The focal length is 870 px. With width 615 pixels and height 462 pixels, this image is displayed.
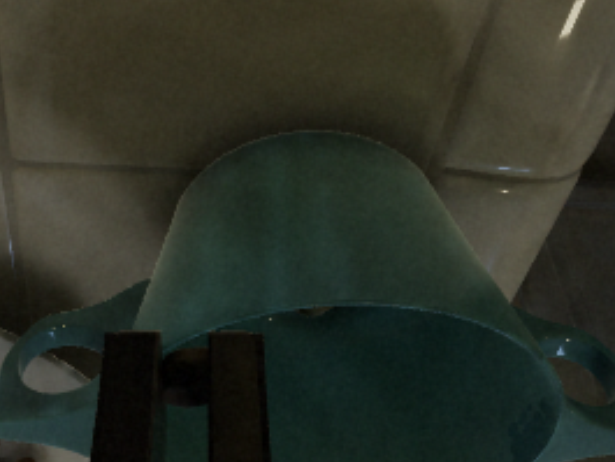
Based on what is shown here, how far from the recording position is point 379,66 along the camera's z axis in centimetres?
19.4

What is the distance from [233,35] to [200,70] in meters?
0.011

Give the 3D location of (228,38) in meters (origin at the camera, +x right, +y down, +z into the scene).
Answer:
(-0.017, -0.041, 0.185)

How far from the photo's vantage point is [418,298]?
15.5 centimetres

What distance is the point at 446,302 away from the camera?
6.18 inches

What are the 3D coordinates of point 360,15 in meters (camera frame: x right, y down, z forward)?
(0.011, -0.045, 0.184)

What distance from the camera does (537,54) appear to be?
0.640 ft

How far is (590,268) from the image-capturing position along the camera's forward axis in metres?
1.288

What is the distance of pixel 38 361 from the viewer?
225mm

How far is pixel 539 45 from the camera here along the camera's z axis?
193 millimetres

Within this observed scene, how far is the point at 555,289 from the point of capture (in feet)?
4.102

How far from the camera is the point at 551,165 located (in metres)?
0.220

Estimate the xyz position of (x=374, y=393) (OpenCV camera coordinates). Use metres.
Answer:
(0.017, 0.043, 0.236)

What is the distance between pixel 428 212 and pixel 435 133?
0.030 meters
